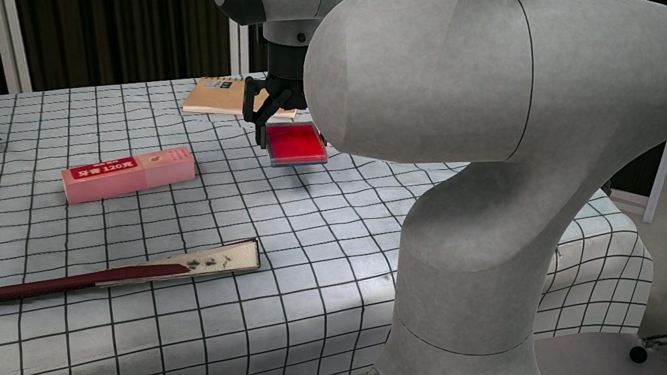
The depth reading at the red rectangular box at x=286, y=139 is 102 cm.
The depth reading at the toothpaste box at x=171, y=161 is 102 cm.
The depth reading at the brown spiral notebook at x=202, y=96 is 130 cm.
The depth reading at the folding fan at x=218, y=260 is 83 cm.
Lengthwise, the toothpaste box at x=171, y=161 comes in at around 18 cm.
